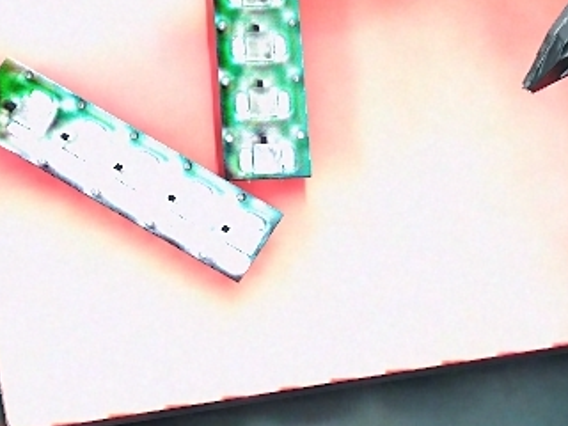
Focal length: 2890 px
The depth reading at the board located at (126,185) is 1.36 meters.
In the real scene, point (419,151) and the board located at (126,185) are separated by 0.15 meters, point to point.
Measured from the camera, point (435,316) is 1.37 meters away.
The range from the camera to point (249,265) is 1.35 meters.
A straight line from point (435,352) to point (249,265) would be 0.10 meters long.
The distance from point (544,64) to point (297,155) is 0.16 meters.
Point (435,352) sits 1.37 meters from the camera.
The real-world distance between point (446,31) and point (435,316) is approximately 0.15 meters.
